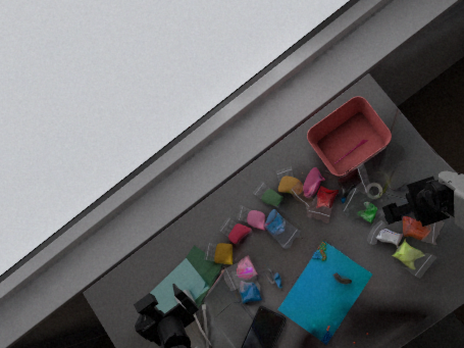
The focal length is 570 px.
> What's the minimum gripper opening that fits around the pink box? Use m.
0.17 meters.
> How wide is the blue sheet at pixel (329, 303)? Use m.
0.15 meters.
